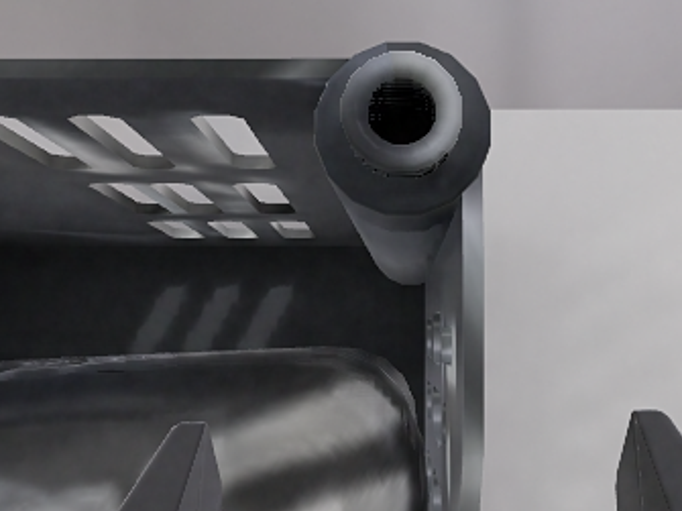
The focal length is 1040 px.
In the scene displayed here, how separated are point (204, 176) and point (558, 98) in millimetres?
1061

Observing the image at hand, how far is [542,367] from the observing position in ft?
0.948

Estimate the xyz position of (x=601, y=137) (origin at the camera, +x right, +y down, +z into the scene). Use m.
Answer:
(0.075, -0.034, 0.293)

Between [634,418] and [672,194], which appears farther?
[672,194]

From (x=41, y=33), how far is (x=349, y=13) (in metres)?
0.367

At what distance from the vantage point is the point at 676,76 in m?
1.190

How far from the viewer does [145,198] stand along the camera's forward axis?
0.301 metres

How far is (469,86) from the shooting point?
0.124 metres

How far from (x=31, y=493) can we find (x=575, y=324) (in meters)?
0.156

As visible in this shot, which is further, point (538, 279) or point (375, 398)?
point (538, 279)

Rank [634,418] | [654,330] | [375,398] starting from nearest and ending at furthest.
[634,418]
[375,398]
[654,330]

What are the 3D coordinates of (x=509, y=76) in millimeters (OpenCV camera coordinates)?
(199, -211, 1205)

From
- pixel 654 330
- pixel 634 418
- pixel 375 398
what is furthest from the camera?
pixel 654 330

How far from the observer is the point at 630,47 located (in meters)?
1.197

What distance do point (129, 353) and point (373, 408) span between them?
0.137m

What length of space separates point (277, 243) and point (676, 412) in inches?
4.74

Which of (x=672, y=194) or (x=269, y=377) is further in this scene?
(x=672, y=194)

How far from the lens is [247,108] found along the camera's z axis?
0.141 metres

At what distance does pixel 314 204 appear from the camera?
0.221 meters

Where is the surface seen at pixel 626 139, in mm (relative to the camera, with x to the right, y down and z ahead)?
(82, -33, 292)

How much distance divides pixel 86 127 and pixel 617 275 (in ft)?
0.584

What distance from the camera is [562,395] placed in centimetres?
28.8

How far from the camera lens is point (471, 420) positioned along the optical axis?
0.124 meters
